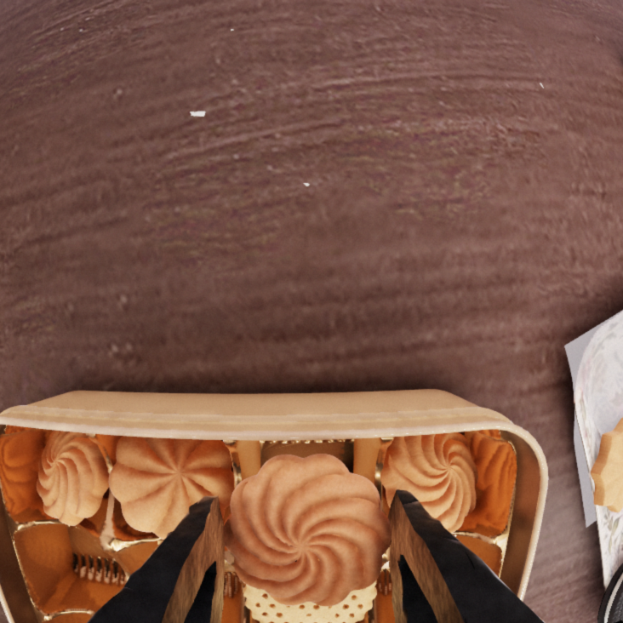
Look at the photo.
the beige cookie box seen at (x=100, y=416) ahead of fingertips along the approach axis (meters) = 0.022
wrist frame vert delta from the tool axis to the beige cookie box seen at (x=100, y=416) (meters) = up by 0.011
the beige cookie box seen at (x=100, y=416) lateral side relative to the gripper = left
lateral move to align with the tan flower cookie seen at (x=622, y=444) (meters) = right by 0.141
